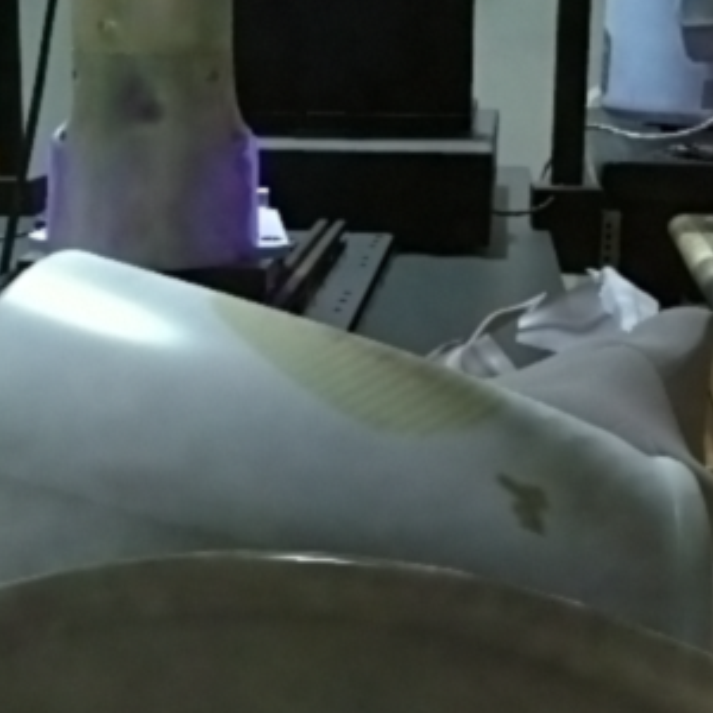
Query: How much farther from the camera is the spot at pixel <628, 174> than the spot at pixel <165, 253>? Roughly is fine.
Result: around 52 cm
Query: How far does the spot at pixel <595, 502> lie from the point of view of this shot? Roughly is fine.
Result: around 16 cm
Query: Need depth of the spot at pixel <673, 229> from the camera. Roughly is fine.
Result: around 127 cm
